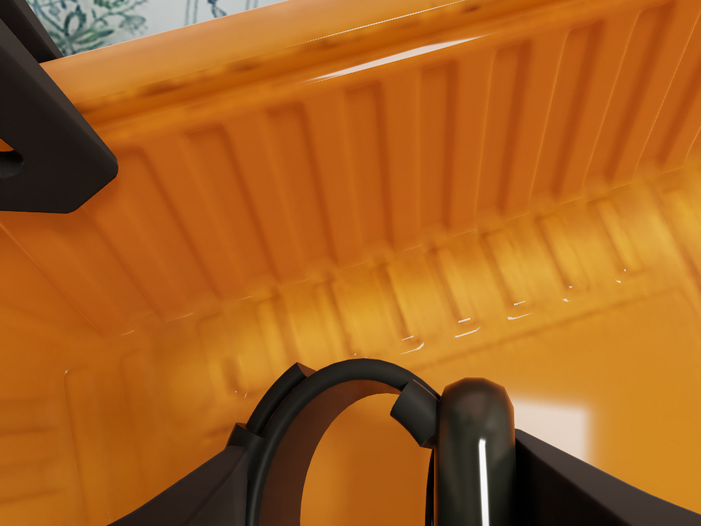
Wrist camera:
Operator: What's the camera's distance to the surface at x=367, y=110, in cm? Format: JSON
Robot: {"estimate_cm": 12.3}
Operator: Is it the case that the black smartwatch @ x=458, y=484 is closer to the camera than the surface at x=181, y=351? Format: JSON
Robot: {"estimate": true}
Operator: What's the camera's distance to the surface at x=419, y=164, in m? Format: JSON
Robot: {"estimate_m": 0.138}
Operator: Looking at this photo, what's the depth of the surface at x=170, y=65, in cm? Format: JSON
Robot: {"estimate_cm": 10.6}
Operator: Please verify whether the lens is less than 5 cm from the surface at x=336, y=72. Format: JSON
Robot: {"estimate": false}
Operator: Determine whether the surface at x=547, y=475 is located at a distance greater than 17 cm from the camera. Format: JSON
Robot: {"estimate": false}
